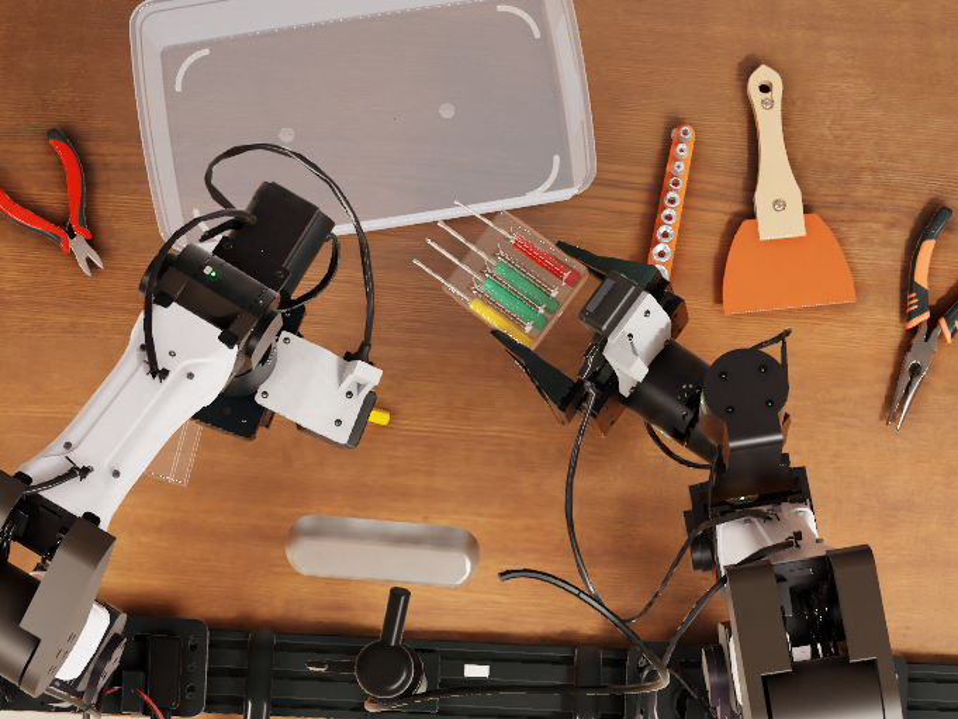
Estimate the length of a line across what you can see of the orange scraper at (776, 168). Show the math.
Actual size ≈ 17.9 cm
Edge pixels: (766, 66), (790, 307)
Size in pixels = √((790 − 766)² + (307 − 66)²) = 242 px
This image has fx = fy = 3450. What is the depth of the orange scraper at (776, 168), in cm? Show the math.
Distance from the camera = focal length × actual size / size in pixels = 3450 × 17.9 / 242 = 255.2 cm
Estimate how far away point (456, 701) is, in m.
2.47
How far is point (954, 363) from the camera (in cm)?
252.2
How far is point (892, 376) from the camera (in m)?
2.52
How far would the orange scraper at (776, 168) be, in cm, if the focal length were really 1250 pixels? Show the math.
Distance from the camera = focal length × actual size / size in pixels = 1250 × 17.9 / 242 = 92.5 cm
